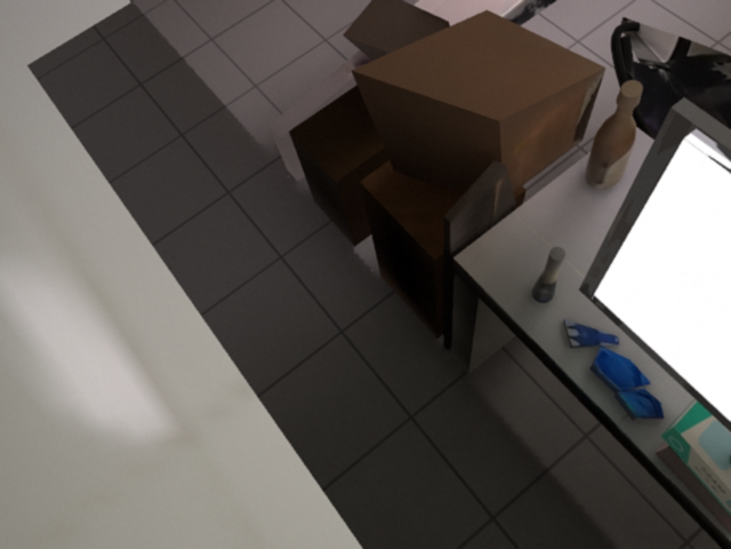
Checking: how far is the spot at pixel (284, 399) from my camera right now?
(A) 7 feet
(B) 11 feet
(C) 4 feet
(A)

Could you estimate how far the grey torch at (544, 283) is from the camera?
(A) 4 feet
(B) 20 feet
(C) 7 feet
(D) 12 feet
(A)

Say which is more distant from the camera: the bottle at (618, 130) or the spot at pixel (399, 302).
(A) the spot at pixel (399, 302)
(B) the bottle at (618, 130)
(A)

